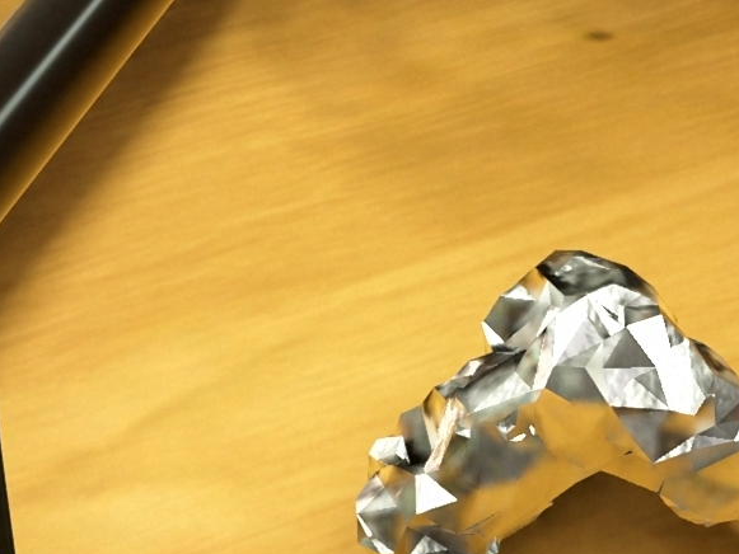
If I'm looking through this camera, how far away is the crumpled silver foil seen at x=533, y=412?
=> 66.0 cm
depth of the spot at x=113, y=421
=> 73.9 cm
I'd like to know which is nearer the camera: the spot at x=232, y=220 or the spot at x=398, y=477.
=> the spot at x=398, y=477
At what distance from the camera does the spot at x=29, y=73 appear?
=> 80.5 cm
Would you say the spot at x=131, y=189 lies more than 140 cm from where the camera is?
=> no
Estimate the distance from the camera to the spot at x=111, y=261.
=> 80.2 cm
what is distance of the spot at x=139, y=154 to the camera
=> 85.0 cm
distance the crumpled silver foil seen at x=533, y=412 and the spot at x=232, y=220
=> 17.4 cm
